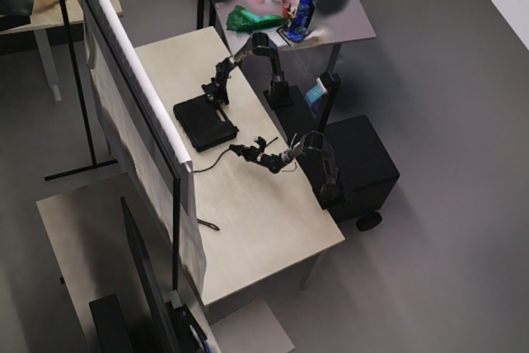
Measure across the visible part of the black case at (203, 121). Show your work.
Real size ~ 22.2 cm
Edge pixels: (185, 133), (223, 110)
Size in pixels = sqrt((223 - 185)**2 + (133 - 110)**2) = 44 px
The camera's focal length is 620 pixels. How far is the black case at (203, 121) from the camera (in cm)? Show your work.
Distance = focal length * real size / size in pixels = 620 * 22.2 / 44 = 312.8 cm
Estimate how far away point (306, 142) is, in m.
2.583
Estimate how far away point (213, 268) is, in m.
2.656
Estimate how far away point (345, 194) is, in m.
2.948
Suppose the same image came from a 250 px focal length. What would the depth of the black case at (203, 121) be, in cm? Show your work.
Distance = focal length * real size / size in pixels = 250 * 22.2 / 44 = 126.1 cm
